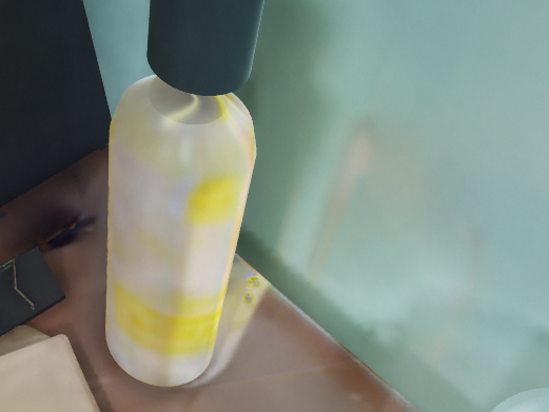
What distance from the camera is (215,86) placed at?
0.150 metres

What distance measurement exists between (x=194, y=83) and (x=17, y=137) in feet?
0.354

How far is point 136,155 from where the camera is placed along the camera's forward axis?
0.156m

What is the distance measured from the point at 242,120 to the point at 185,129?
1.4 cm

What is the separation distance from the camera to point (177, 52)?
0.145m

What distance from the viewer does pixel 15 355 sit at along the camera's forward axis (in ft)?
0.695

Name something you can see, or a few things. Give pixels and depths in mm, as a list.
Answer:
- yellow bottle (187,266): 176 mm

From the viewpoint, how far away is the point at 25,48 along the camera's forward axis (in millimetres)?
215

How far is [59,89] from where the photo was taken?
237 mm

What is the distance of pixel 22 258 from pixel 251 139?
99 millimetres

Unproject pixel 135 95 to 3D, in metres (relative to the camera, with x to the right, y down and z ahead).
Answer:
(-0.029, -0.023, 0.160)

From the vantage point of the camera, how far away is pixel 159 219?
16.4cm

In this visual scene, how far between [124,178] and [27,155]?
9.6 cm

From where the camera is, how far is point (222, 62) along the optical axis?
146mm

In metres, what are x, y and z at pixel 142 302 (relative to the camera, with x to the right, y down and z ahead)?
(-0.033, 0.024, 0.189)
